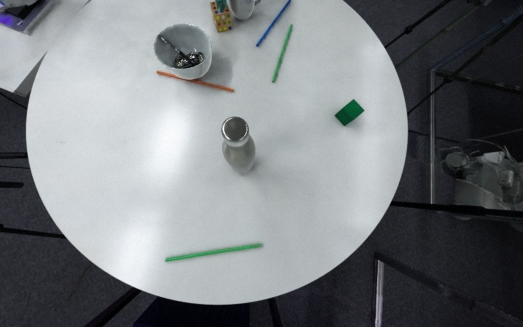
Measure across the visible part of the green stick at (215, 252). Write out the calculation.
Real span: about 24.9 cm
Edges: (164, 260), (261, 245)
Apparent span = sqrt((261 - 164)^2 + (260 - 245)^2) = 98 px
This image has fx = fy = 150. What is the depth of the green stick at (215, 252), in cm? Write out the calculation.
Distance = focal length * real span / apparent span = 150 * 24.9 / 98 = 38.1 cm
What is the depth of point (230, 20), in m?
0.509
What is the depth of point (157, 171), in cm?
43.2
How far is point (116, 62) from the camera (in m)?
0.485
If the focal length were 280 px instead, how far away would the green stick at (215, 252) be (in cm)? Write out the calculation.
Distance = focal length * real span / apparent span = 280 * 24.9 / 98 = 71.1 cm
